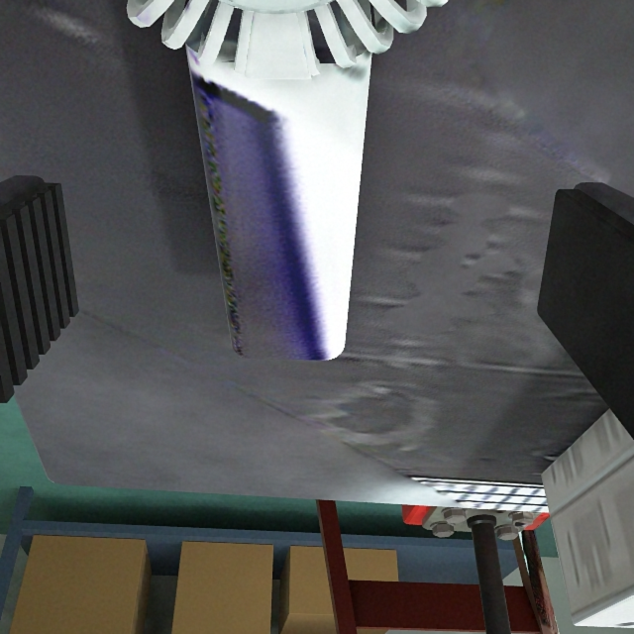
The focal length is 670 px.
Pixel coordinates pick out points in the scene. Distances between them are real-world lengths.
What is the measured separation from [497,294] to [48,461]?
0.20m

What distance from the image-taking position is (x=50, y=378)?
228 mm

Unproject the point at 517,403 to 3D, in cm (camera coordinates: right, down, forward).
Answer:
(7.2, 3.1, 24.2)

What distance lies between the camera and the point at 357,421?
0.25 meters

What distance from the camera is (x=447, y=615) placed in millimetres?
1076

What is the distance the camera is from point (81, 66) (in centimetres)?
13.4

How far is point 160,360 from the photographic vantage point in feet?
0.72

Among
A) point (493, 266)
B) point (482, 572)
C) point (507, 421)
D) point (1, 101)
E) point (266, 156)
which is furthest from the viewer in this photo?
point (482, 572)

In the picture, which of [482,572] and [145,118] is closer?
[145,118]

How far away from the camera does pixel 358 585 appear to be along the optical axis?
1085 millimetres

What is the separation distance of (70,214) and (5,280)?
92 mm

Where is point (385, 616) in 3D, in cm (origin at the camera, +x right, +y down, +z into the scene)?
(10.9, 47.2, 106.3)

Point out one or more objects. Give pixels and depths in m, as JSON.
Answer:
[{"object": "dark red chair", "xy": [364, 597], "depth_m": 1.075}, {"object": "handheld fan", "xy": [253, 106], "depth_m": 0.106}]

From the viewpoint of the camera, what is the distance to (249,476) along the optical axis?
29.3cm

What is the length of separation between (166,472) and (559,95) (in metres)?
0.22

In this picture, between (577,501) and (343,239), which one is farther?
(577,501)

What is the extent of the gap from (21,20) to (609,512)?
22.9 cm

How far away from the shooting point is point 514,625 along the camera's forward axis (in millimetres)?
1082
